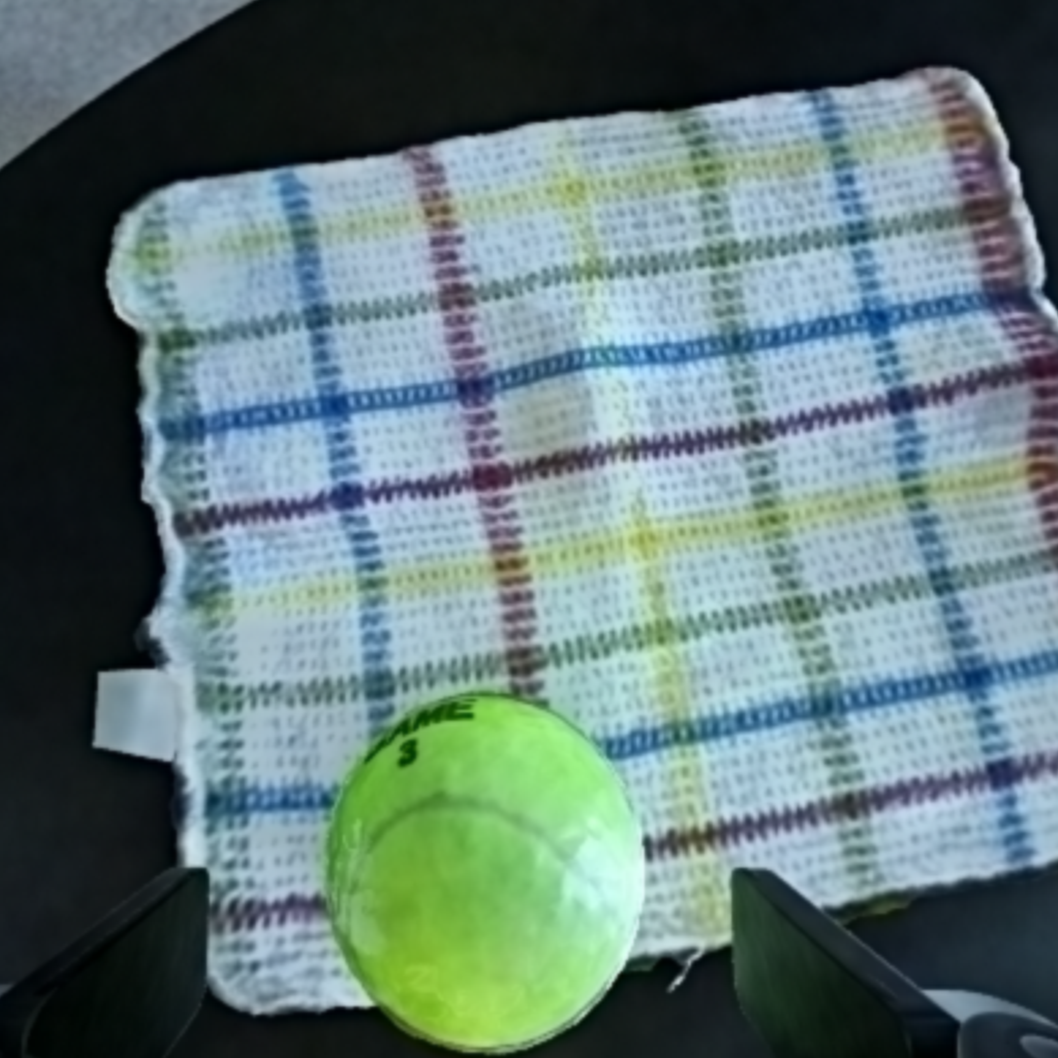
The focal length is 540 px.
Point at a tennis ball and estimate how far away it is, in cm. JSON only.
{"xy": [537, 863], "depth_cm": 9.0}
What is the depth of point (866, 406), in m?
0.166
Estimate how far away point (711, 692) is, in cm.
15.8
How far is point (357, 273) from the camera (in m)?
0.169
